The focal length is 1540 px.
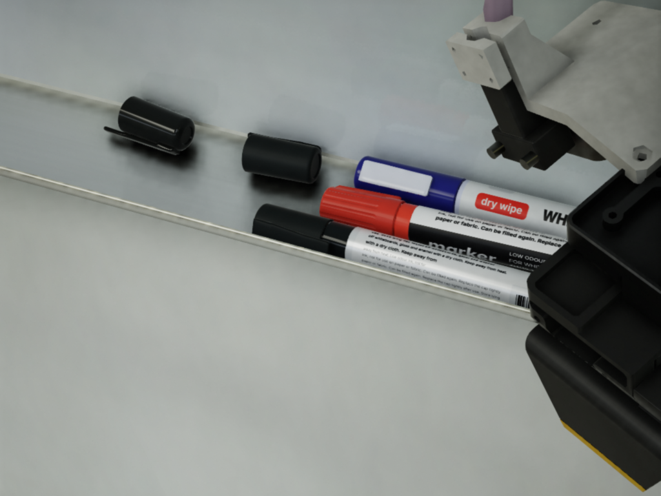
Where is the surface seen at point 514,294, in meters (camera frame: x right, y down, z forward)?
(0.069, 0.018, 0.580)

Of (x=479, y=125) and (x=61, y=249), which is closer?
(x=479, y=125)

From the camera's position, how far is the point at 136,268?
80.2 cm

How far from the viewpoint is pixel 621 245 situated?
439 mm

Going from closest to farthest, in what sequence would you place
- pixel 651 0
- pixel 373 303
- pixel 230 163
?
pixel 651 0 → pixel 230 163 → pixel 373 303

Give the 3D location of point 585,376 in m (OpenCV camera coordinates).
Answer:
(0.075, 0.038, 0.454)

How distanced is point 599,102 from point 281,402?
0.407 meters

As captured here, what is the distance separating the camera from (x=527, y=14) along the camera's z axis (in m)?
0.552

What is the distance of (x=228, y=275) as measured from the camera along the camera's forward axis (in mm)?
770

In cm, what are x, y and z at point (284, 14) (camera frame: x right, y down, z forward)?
(-1.8, -9.2, 60.6)

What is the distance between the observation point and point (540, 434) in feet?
2.459

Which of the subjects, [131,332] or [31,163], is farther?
[131,332]

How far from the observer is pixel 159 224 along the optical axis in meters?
0.764

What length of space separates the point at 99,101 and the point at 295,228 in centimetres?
13.9

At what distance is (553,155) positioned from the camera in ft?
1.598

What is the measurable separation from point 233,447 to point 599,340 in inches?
18.79

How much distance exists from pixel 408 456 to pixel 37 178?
272mm

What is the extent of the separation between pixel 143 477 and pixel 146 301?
18.8 centimetres

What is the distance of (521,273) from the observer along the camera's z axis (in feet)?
1.912

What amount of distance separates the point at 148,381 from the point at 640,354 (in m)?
0.485

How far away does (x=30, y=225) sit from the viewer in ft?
2.680

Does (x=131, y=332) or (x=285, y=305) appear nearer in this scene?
(x=285, y=305)

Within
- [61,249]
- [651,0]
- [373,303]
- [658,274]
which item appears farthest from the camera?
[61,249]
